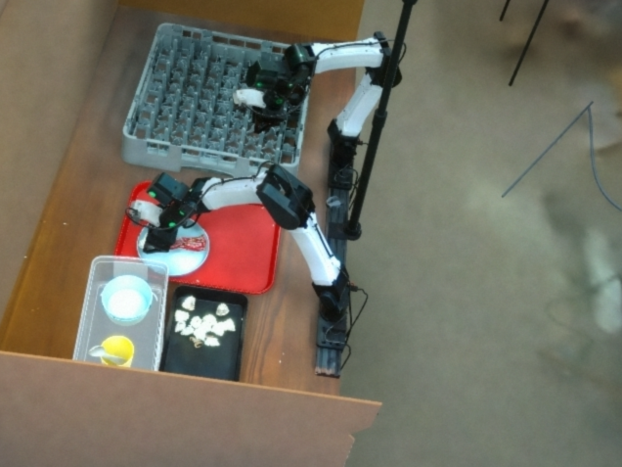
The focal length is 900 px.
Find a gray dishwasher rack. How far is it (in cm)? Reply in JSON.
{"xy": [166, 38], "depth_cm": 281.5}
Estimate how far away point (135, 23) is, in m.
2.925
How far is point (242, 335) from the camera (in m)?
2.161
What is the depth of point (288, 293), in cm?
228.5
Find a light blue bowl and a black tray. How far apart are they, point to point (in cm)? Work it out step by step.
Light blue bowl: pixel (128, 291), depth ≈ 220.8 cm
Black tray: pixel (230, 363), depth ≈ 212.7 cm
Offset in the image plane ≈ 29.7 cm
Depth offset = 220.8 - 212.7 = 8.1 cm
Straight-line distance = √(offset in the image plane² + depth offset²) = √(29.7² + 8.1²) = 30.8 cm
